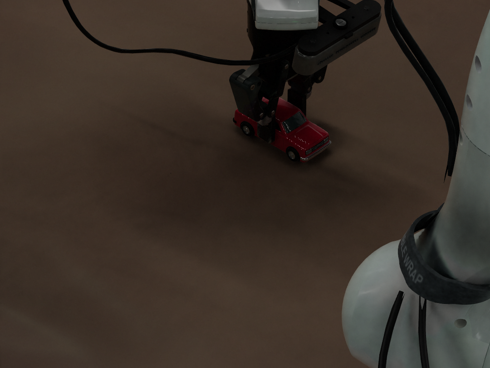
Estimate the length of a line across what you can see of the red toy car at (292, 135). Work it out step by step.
Real size ~ 4.6 cm
Edges: (281, 150), (307, 118)
Size in pixels = sqrt((307 - 281)**2 + (150 - 118)**2) = 41 px
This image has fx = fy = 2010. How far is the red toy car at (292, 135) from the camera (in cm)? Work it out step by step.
Depth = focal length * real size / size in pixels = 2010 * 4.6 / 41 = 225.5 cm
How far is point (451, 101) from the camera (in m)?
1.410
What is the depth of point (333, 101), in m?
2.262
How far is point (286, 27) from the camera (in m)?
2.018
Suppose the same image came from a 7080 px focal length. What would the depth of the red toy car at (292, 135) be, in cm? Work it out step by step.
Depth = focal length * real size / size in pixels = 7080 * 4.6 / 41 = 794.3 cm
